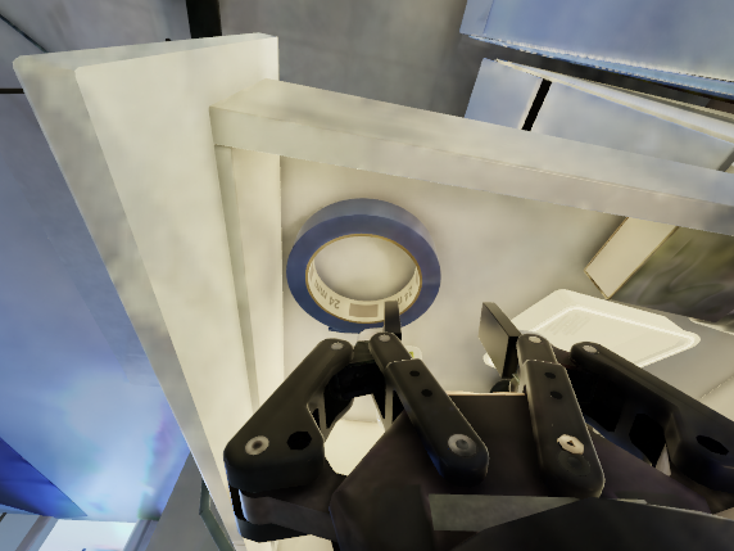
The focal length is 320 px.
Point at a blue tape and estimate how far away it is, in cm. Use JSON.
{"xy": [315, 290], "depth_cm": 23.3}
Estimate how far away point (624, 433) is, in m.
0.106
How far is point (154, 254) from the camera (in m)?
0.093
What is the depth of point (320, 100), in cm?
14.8
